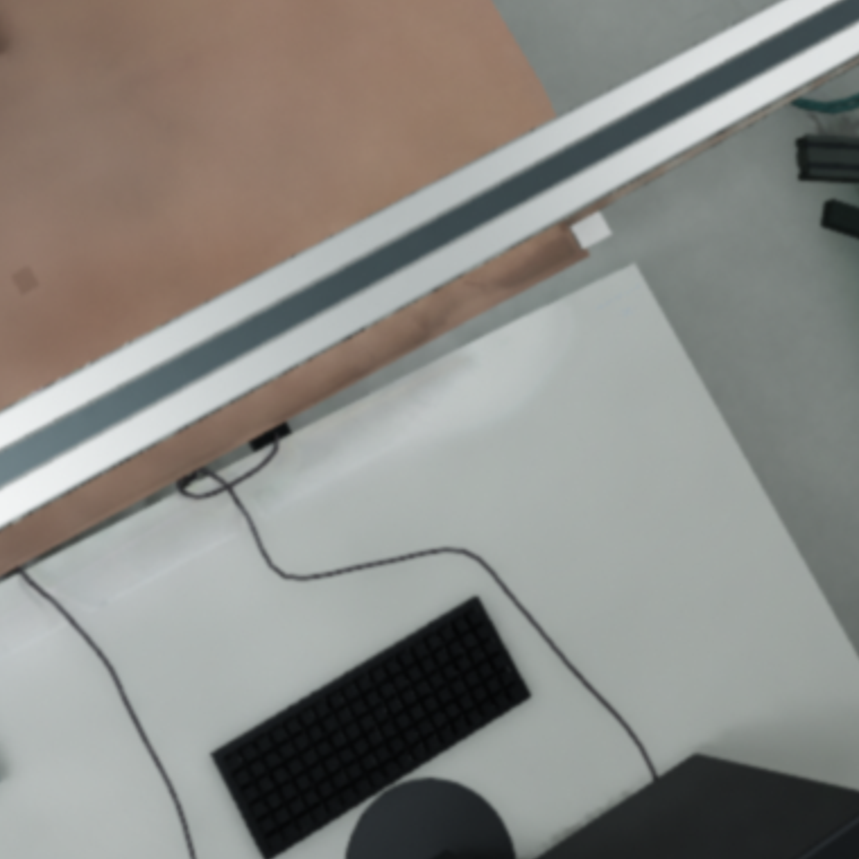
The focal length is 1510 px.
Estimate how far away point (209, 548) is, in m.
1.731
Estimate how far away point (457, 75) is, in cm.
191.2
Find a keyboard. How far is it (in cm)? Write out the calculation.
Location: (371, 713)
Edge pixels: (237, 808), (506, 647)
Size in pixels = √((506 - 237)² + (808 - 647)²) = 313 px
Physical size ≈ 35.9 cm
Depth = focal length · physical size / size in pixels = 1510 · 35.9 / 313 = 173.2 cm
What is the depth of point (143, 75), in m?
1.837
